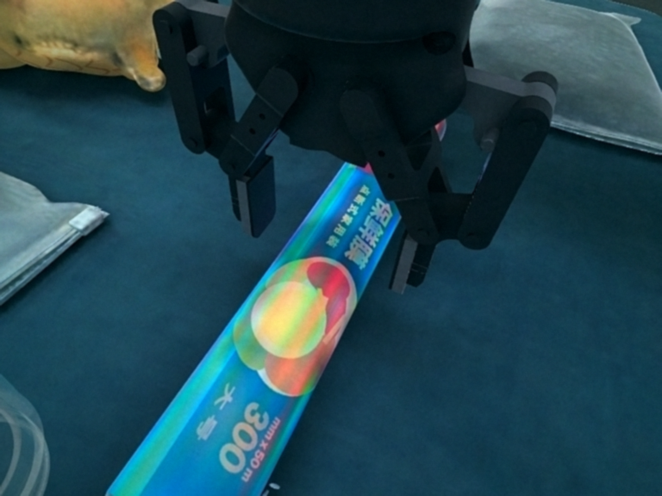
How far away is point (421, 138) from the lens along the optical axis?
177 mm

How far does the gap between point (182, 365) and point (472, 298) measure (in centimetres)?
15.7

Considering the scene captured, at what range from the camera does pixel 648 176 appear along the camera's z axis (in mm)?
347

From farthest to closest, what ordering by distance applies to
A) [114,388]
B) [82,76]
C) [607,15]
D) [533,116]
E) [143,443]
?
1. [607,15]
2. [82,76]
3. [114,388]
4. [143,443]
5. [533,116]

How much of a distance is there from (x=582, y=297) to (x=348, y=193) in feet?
0.48

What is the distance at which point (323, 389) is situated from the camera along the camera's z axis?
0.708 ft

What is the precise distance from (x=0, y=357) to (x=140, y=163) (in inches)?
5.90

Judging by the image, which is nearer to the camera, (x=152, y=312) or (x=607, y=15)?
(x=152, y=312)

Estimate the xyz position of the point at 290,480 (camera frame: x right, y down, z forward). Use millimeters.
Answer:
(-17, 95, 189)

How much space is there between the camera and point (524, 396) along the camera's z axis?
0.724 ft

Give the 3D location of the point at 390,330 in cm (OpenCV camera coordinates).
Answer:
(3.1, 4.3, 24.0)

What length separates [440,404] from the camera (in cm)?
21.5

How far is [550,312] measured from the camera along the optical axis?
0.838 feet

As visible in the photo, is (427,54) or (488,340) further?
(488,340)

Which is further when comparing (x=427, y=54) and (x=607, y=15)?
(x=607, y=15)

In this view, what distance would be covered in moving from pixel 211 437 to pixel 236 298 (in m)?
0.10

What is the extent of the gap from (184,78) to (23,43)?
0.24 meters

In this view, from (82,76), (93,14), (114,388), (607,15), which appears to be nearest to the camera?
(114,388)

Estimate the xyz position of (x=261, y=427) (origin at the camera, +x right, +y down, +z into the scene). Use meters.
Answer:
(-0.024, 0.063, 0.163)

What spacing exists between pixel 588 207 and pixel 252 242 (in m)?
0.23

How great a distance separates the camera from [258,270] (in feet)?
0.85

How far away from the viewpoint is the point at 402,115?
0.15m

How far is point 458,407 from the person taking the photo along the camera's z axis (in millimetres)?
215
